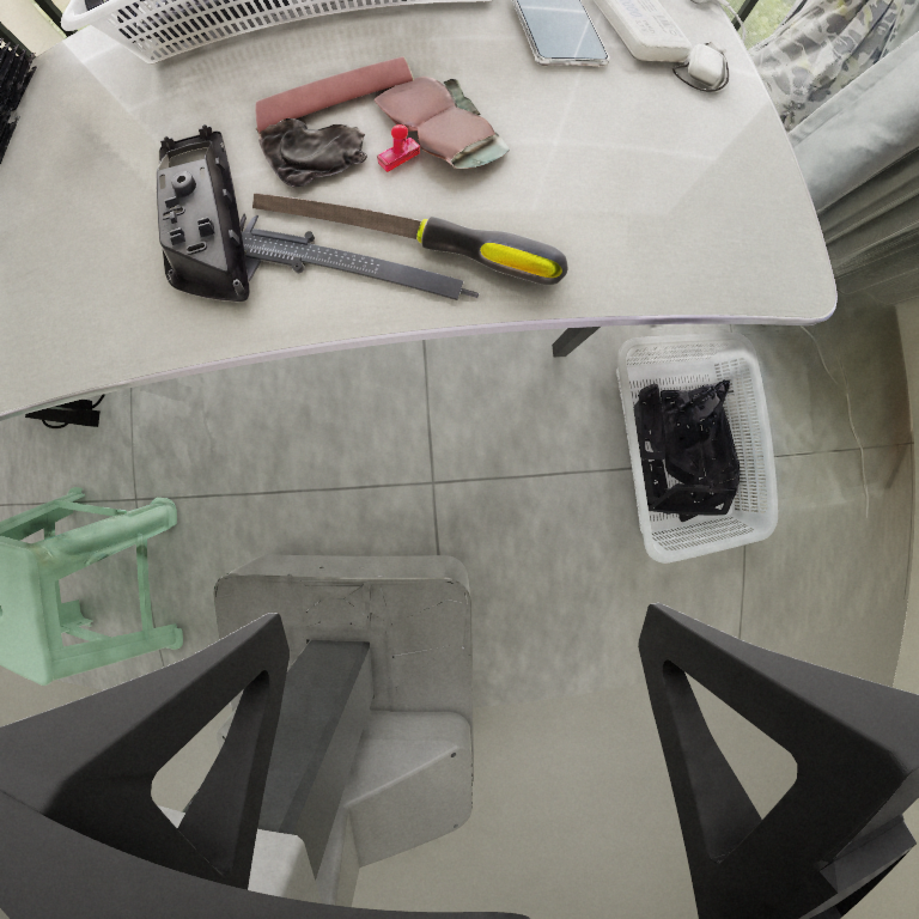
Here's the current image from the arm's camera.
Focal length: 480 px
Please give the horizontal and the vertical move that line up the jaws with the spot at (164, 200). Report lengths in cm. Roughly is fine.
24 left / 17 up
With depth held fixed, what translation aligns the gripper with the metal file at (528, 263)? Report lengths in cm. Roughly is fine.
5 right / 9 up
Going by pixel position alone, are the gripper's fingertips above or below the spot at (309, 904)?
Above
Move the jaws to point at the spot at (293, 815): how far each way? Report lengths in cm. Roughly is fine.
16 left / 37 down
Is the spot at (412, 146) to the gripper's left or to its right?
left
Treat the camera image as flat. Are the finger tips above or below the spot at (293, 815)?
Above
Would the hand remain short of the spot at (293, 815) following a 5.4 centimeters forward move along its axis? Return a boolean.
True
